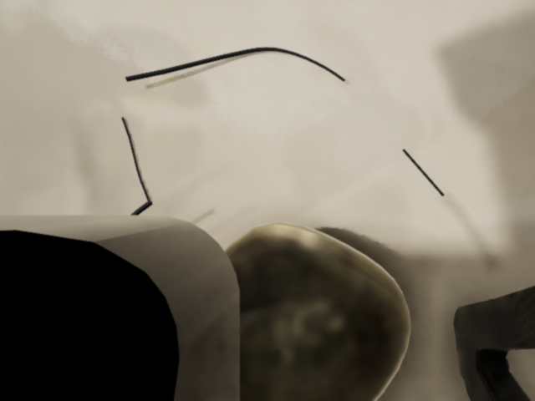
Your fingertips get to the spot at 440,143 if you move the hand 4.9 cm right, 5.4 cm up and 2.7 cm forward.
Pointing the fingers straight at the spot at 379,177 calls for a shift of 2.8 cm right and 4.2 cm up.
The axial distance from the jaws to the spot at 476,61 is 3.1 cm.
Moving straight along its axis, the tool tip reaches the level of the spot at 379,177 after 2.6 cm.
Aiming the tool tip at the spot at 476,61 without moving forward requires 6.2 cm right and 8.2 cm up.
